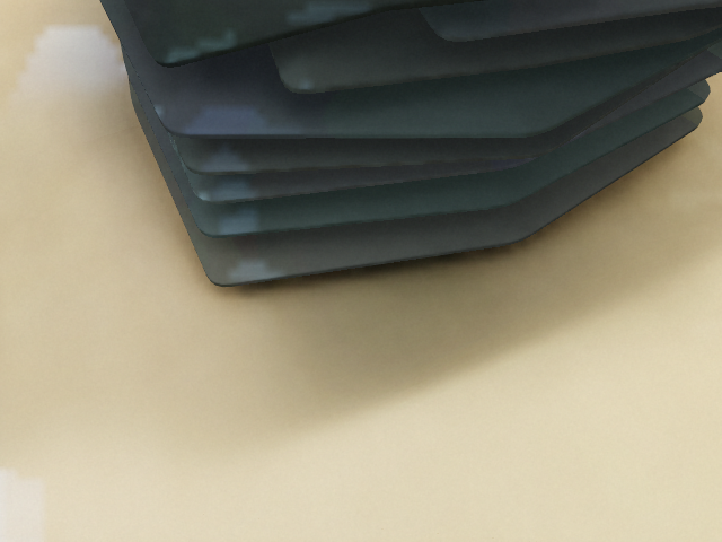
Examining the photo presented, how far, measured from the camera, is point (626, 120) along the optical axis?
0.666 feet

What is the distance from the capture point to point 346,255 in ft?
0.628

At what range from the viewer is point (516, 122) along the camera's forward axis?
0.512ft

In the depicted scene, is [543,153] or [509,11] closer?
[509,11]

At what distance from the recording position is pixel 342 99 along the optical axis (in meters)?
0.157

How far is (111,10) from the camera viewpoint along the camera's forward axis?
0.581ft

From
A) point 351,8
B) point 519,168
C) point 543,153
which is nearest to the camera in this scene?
point 351,8

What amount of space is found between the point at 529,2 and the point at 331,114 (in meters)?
0.048

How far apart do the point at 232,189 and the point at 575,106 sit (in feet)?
0.276

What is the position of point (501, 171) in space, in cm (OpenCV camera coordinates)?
(3.8, -2.7, 19.1)

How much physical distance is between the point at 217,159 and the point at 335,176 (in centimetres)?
3.0

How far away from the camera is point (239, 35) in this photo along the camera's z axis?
0.470ft

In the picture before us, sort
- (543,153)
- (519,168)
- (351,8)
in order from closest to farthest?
(351,8), (543,153), (519,168)

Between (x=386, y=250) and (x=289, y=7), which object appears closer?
(x=289, y=7)

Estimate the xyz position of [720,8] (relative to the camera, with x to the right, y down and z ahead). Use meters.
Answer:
(0.082, -0.060, 0.159)

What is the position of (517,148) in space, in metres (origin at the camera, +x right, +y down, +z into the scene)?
(0.037, -0.029, 0.168)

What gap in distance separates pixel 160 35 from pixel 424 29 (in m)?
0.057

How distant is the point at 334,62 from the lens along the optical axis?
0.147 m

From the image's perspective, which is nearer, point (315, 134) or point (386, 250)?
point (315, 134)

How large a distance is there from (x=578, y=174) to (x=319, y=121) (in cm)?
8.9

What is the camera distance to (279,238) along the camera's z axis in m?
0.192

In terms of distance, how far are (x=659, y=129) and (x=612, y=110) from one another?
0.049 metres

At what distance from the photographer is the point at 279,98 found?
0.157m
